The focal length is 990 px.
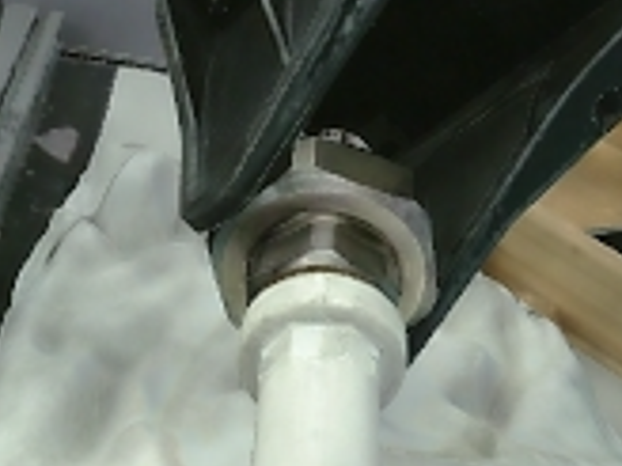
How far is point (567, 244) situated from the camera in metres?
0.513

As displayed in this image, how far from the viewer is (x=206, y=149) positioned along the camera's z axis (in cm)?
18.7

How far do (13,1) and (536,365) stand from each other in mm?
484

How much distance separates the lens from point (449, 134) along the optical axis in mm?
232

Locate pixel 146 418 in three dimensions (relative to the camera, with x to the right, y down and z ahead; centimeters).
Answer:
(-6.5, 7.3, 38.6)

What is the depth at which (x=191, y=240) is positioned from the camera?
0.511 metres

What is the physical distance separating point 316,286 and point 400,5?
10.1cm

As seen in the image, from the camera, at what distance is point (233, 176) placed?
167 millimetres

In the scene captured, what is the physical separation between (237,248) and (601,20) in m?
0.104

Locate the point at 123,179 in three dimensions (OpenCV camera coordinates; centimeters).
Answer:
(-9.3, -2.5, 50.0)

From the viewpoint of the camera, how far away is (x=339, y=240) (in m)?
0.165

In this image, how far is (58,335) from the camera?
0.436 metres

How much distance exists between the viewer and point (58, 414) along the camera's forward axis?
0.385 metres

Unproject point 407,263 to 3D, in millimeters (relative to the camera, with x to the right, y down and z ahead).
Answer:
(17, 6, 176)

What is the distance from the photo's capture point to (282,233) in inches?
6.73
